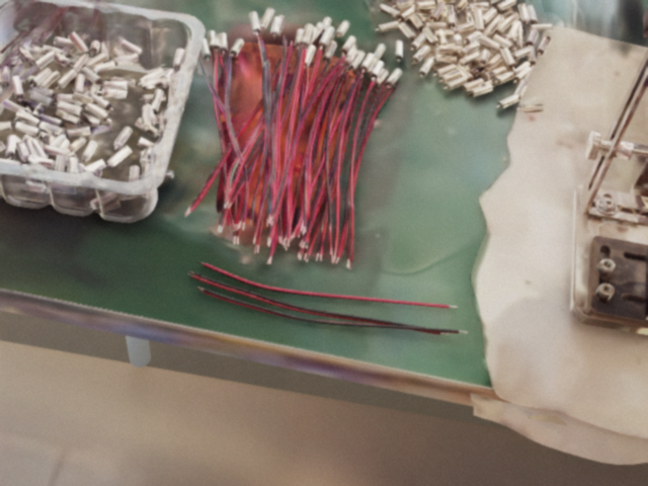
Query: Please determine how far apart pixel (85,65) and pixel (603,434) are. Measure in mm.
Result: Around 363 mm
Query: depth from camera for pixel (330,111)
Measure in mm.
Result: Around 597 mm
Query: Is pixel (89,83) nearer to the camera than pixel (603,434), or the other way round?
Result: Pixel (603,434)
